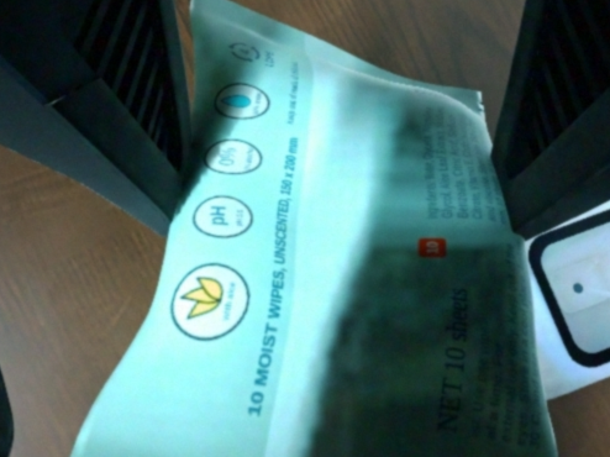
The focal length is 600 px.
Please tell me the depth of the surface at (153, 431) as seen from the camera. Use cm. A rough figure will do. approximately 8 cm
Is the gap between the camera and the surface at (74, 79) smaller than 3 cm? nope
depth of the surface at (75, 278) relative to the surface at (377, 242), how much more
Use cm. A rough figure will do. approximately 19 cm
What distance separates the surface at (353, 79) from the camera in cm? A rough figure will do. approximately 14 cm
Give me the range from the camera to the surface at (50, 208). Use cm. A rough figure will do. approximately 30 cm
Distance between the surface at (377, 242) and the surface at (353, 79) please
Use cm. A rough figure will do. approximately 5 cm
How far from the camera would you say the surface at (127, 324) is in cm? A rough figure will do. approximately 30 cm
